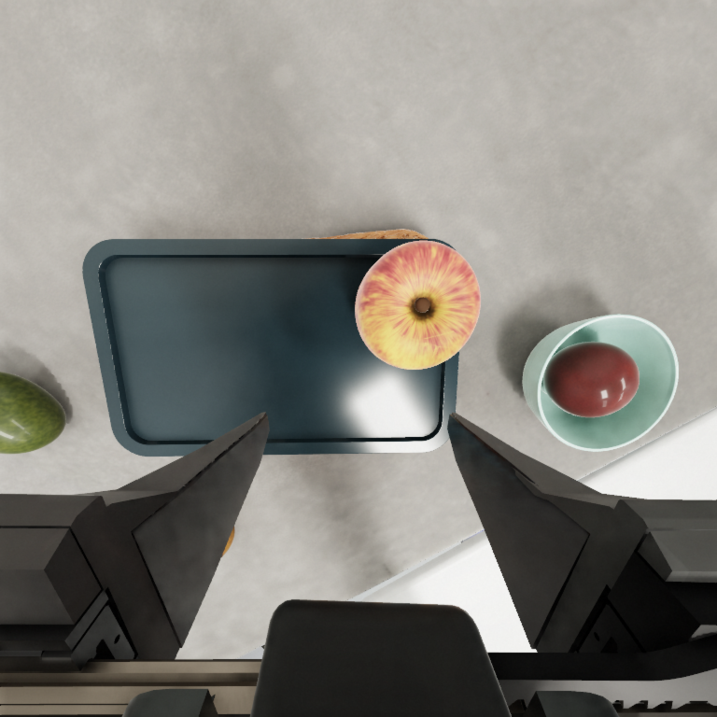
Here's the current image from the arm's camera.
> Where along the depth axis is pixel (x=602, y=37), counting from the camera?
23.6 cm.
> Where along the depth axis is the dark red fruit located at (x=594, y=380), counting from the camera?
22.1 cm.
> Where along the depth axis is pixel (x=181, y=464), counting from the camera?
8.4 cm.
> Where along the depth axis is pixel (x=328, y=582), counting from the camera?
33.1 cm.
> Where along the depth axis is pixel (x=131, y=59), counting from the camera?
23.2 cm.
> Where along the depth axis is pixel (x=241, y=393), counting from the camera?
21.3 cm.
